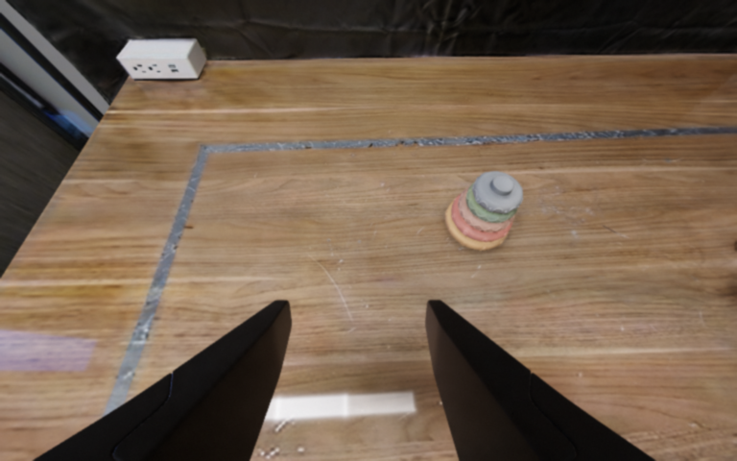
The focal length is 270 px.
Q1. Still short of point (424, 277) after the jaws advance 610 mm straight ahead? Return a boolean.
A1. False

Q2. Need depth of point (320, 311) from the camera. Give it in mm.
A2. 348 mm.

Q3. What move in the gripper's own frame would carry the fingertips to point (513, 349) (mm)?
A3. 182 mm to the right / 198 mm down / 183 mm forward.

Q4. need to line the fingers up with point (320, 311), which way, left or right?
A4. Left.

